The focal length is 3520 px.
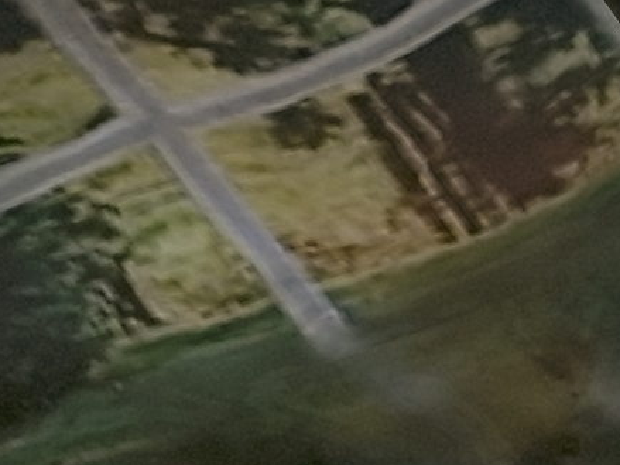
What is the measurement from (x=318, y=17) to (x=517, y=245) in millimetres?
112

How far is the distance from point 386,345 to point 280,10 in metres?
0.143

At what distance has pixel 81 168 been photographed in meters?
1.003

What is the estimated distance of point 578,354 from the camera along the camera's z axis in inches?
41.78

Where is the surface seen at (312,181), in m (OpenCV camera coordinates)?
(0.001, -0.014, 0.993)

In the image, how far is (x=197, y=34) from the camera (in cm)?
95.6

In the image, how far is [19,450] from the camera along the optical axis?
1.085m

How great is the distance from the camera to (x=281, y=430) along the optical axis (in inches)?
42.39

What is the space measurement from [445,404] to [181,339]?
0.283ft

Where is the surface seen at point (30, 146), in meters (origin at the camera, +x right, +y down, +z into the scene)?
(-0.079, -0.024, 0.995)

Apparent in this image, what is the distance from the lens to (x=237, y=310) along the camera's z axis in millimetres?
1036

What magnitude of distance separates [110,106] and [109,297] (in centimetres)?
7.7

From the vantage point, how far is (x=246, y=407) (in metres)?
1.067

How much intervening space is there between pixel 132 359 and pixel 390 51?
0.499 ft

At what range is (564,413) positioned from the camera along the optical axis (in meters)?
1.081

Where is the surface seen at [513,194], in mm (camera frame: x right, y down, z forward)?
(58, -11, 1001)

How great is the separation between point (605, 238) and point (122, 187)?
14.2 centimetres

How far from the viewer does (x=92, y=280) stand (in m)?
1.034
